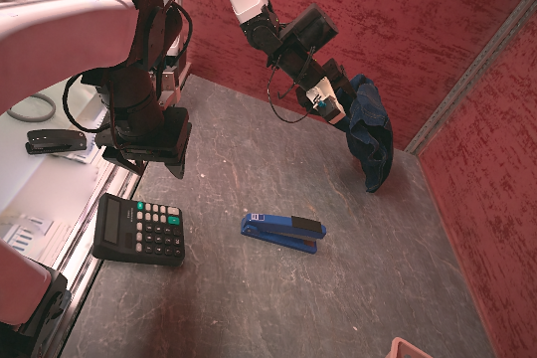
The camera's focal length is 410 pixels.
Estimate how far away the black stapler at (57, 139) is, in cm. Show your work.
Actual size ≈ 10.4 cm
Edges: (27, 142), (86, 137)
Size in the image = √((86 - 27)² + (142 - 137)²) = 59 px
Depth = focal length · actual size / size in the image = 410 · 10.4 / 59 = 72.3 cm
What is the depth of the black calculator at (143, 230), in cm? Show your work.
Actual size ≈ 14.4 cm
Edges: (95, 224), (183, 236)
Size in the image = √((183 - 95)² + (236 - 224)²) = 89 px
Depth = focal length · actual size / size in the image = 410 · 14.4 / 89 = 66.3 cm
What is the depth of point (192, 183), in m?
0.825
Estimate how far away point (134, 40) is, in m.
0.341
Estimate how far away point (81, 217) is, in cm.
68.1
